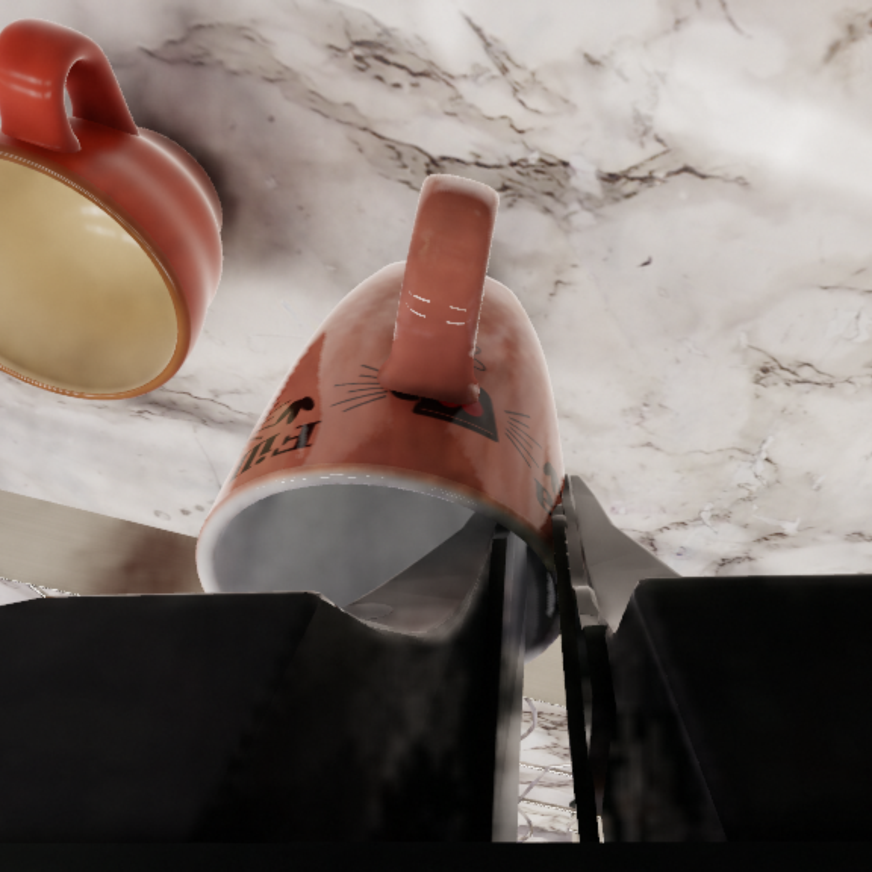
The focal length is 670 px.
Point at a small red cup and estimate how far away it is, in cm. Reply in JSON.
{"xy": [73, 288], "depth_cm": 18.7}
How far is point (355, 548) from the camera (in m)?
0.16
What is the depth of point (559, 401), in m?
0.24
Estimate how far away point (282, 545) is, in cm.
14.6
